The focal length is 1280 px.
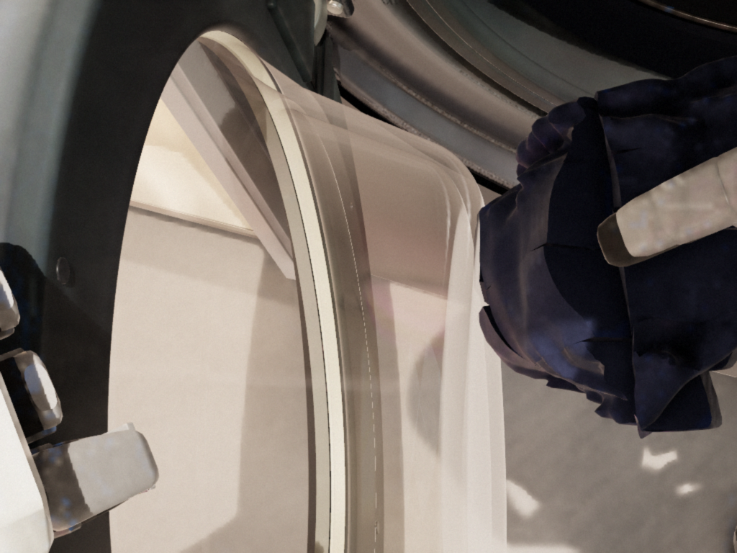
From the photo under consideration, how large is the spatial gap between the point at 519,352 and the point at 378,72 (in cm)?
29.8

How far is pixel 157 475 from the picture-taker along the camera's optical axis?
0.956 feet

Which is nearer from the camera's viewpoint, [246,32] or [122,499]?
[122,499]

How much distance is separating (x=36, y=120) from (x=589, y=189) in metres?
0.191

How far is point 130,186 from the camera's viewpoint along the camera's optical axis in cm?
39.5

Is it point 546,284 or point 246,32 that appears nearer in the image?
point 546,284

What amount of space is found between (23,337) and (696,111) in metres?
0.232

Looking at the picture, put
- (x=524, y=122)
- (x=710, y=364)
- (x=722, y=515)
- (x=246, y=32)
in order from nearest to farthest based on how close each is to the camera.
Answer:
(x=710, y=364) < (x=246, y=32) < (x=524, y=122) < (x=722, y=515)

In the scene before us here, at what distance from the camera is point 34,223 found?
1.079ft

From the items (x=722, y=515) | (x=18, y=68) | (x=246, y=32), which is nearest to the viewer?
(x=18, y=68)

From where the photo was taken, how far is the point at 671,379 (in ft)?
1.344

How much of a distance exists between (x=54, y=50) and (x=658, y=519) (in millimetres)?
704

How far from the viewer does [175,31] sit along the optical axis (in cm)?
44.3

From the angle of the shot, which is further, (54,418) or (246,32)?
(246,32)

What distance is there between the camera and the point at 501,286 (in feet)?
1.527

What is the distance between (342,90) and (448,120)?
0.079m

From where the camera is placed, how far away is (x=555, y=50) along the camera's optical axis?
27.67 inches

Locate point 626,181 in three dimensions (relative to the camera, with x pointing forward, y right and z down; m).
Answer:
(0.416, 0.084, -0.031)

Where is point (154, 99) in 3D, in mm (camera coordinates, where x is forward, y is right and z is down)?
(419, -70, -58)

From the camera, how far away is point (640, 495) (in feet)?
3.119

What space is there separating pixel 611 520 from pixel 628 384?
553mm

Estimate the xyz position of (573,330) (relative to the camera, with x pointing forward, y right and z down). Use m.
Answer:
(0.427, 0.068, 0.018)

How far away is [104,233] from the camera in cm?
37.1
